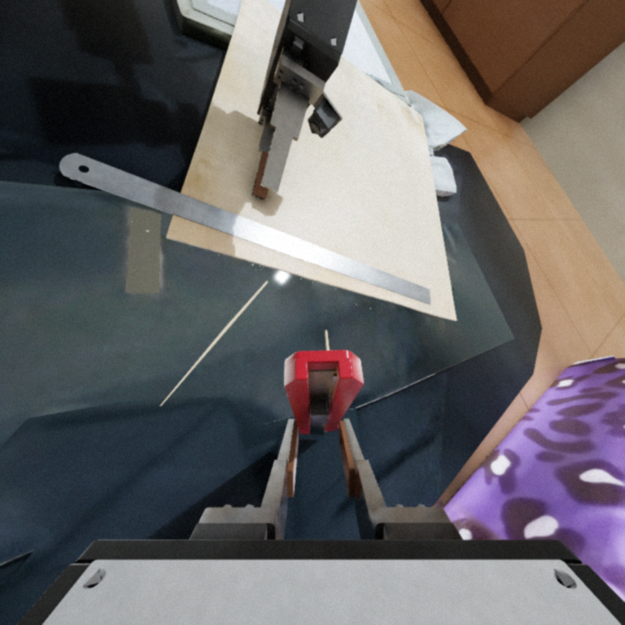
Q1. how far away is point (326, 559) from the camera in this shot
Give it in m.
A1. 0.070 m

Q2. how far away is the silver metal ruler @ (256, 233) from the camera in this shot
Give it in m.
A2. 0.279 m

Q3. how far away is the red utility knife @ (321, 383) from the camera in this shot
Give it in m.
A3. 0.104 m

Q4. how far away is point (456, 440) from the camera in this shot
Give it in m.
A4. 0.324 m

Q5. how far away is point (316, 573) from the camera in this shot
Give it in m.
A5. 0.067 m

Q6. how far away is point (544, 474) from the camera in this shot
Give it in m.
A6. 0.279 m

